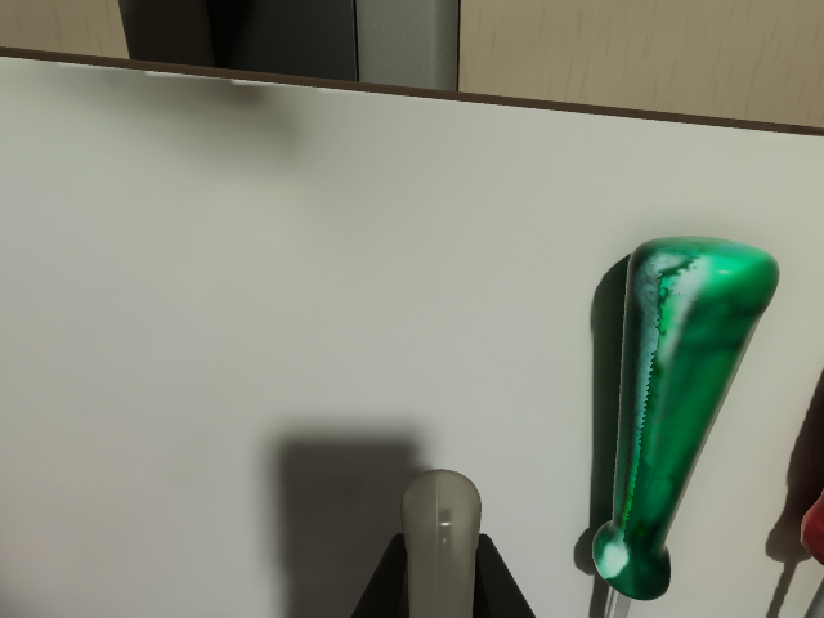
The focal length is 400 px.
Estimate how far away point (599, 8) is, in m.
0.705
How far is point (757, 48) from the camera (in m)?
0.724
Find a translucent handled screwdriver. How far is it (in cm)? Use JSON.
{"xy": [433, 569], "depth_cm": 7.2}
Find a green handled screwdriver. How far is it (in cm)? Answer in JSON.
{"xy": [668, 389], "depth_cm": 8.4}
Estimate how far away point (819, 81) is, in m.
0.740
